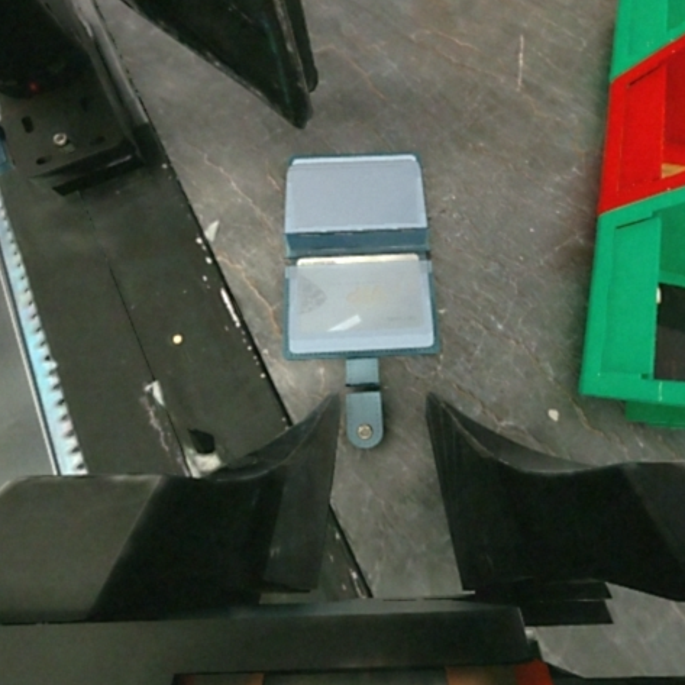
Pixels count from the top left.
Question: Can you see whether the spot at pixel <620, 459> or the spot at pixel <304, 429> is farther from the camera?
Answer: the spot at pixel <620, 459>

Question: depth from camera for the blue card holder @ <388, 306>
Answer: 7.3 inches

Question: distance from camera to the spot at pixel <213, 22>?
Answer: 5.4 inches

